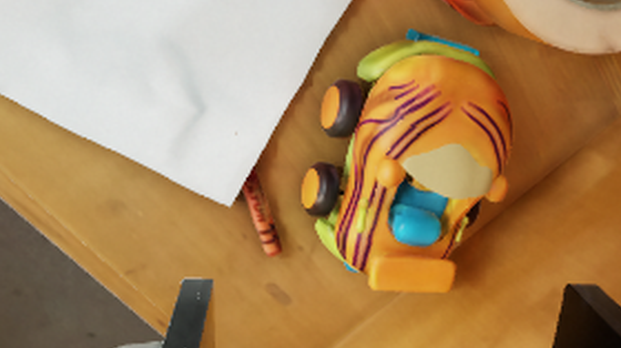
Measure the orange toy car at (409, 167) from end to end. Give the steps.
Physical size ~ 12.6 cm
Endpoints: (379, 290), (441, 37)
Apparent size = sqrt((441 - 379)**2 + (290 - 37)**2) = 260 px
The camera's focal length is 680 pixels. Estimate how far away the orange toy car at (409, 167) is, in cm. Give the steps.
Distance from the camera = focal length * physical size / apparent size = 680 * 12.6 / 260 = 33.0 cm
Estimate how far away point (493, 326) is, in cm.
36.1
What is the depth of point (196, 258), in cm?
37.2
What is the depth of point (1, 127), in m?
0.31
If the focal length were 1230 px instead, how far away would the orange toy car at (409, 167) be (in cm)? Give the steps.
Distance from the camera = focal length * physical size / apparent size = 1230 * 12.6 / 260 = 59.6 cm
